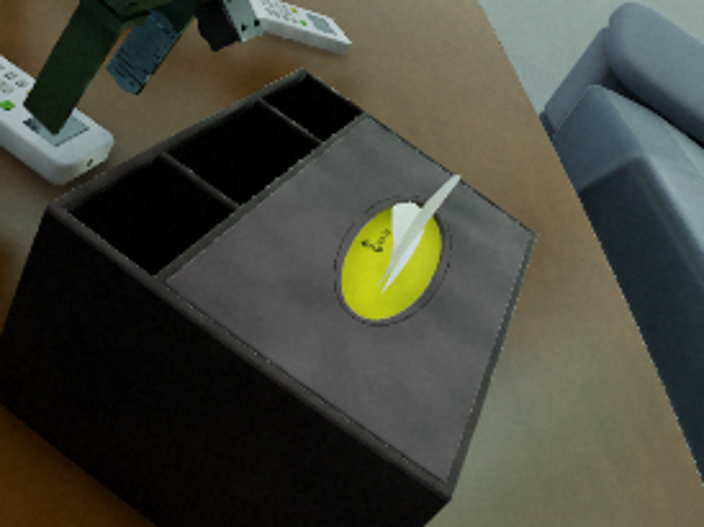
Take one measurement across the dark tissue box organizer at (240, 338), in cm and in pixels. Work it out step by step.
Actual span ~ 16.3 cm
Opposite edges: (79, 187), (464, 463)
Span in the image = sqrt((464 - 79)**2 + (463 - 187)**2) = 474 px
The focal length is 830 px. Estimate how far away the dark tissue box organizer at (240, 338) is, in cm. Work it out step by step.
Depth = focal length * actual span / span in the image = 830 * 16.3 / 474 = 28.5 cm
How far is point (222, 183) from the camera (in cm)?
42.2
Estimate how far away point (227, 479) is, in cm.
28.1
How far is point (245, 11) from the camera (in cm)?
38.5
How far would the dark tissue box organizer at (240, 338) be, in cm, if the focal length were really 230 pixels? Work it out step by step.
Depth = focal length * actual span / span in the image = 230 * 16.3 / 474 = 7.9 cm
